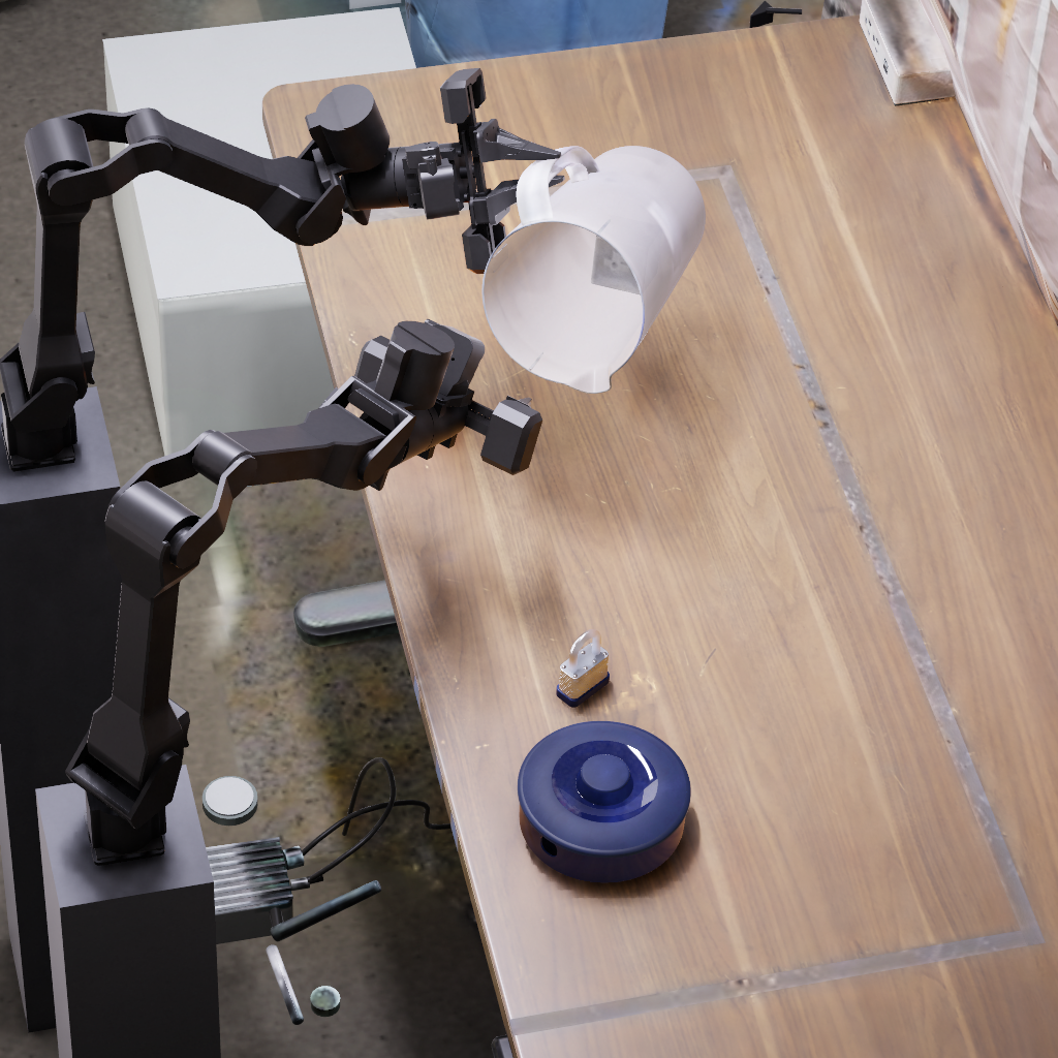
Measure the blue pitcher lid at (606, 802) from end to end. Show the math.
Real size ≈ 15.4 cm
Opposite edges: (519, 802), (689, 802)
Size in pixels = 689 - 519 = 170 px
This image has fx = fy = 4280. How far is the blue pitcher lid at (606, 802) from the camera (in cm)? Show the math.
Depth = focal length * real size / size in pixels = 4280 * 15.4 / 170 = 387.7 cm
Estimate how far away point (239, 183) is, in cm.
400.1
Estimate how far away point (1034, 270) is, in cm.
439.5
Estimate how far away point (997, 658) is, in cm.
406.5
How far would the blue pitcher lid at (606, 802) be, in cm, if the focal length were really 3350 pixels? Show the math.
Depth = focal length * real size / size in pixels = 3350 * 15.4 / 170 = 303.5 cm
